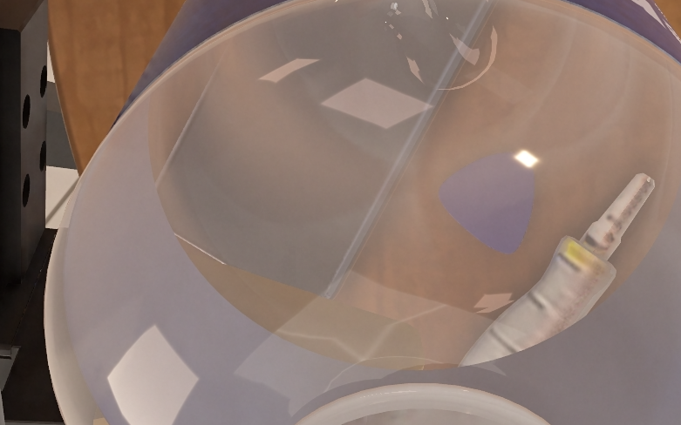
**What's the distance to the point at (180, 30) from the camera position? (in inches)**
5.0 in

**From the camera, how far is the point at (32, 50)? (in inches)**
7.4 in

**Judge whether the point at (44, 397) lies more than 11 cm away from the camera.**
yes

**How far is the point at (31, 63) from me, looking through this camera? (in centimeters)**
18.9 cm

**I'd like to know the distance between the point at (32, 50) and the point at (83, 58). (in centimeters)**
18.6 cm

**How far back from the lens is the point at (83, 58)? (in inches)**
14.5 in

